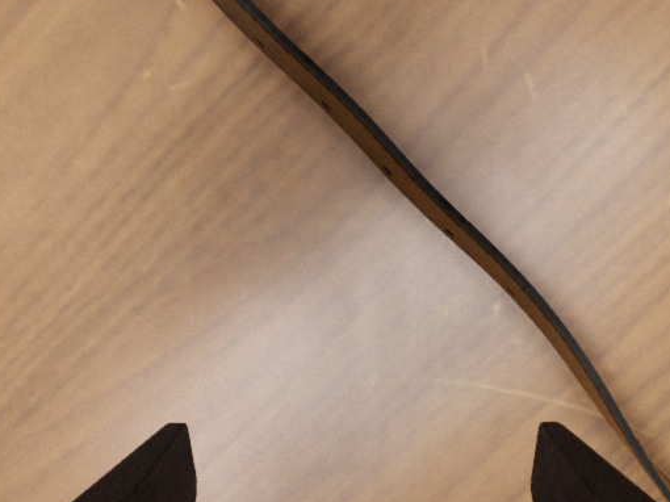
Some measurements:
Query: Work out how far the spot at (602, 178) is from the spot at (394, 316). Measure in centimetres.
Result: around 7.4 centimeters
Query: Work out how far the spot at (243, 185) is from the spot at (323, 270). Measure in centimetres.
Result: around 3.5 centimeters
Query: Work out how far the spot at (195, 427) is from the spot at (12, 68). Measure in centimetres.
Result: around 12.2 centimeters
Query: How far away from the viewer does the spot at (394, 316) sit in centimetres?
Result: around 21.5 centimeters
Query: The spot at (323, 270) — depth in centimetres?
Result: around 21.3 centimeters
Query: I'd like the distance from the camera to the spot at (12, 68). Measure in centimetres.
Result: around 20.6 centimeters
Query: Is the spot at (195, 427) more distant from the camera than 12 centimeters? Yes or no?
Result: yes
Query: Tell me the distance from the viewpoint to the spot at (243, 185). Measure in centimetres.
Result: around 20.9 centimeters
